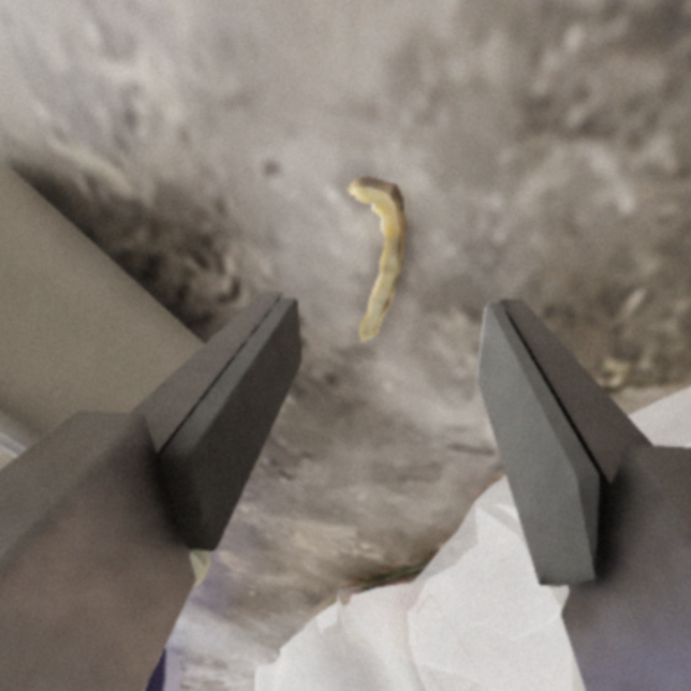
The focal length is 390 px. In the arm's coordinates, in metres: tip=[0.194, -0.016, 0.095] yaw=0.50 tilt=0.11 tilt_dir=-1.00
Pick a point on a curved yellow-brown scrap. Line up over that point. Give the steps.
Curved yellow-brown scrap: pixel (376, 191)
Spot straight below the gripper: (393, 244)
Gap right in the image ≈ -0.005 m
Gap up in the image ≈ 0.015 m
Image right, in the arm's axes = (cos(yaw), sin(yaw)) = (cos(0.50), sin(0.50)) = (0.878, 0.479)
Image up, in the arm's axes = (-sin(yaw), cos(yaw)) = (-0.479, 0.878)
Move = gap right × image right + gap up × image up = -0.005 × (0.878, 0.479) + 0.015 × (-0.479, 0.878) = (-0.012, 0.011) m
Goal = tip + move = (0.194, -0.016) + (-0.012, 0.011) = (0.182, -0.005) m
Distance to move = √((-0.012)² + 0.011²) = 0.016 m
Lined up already (within 0.02 m)? 0.016 < 0.02, so yes
